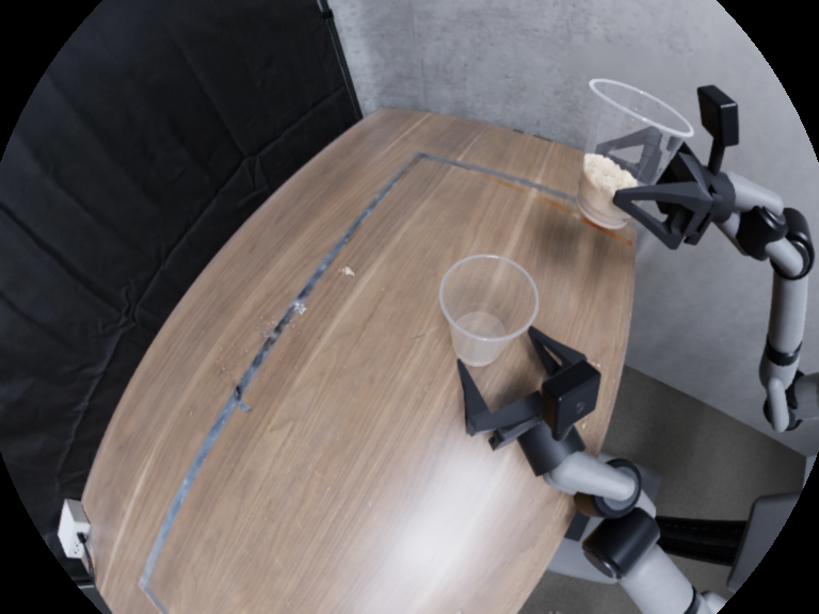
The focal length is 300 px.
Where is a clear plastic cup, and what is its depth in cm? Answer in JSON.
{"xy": [493, 294], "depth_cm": 33.3}
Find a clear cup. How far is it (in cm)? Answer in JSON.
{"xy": [628, 159], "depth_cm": 16.6}
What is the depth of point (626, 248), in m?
0.426
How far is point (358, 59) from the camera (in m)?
0.642
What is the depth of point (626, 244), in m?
0.431
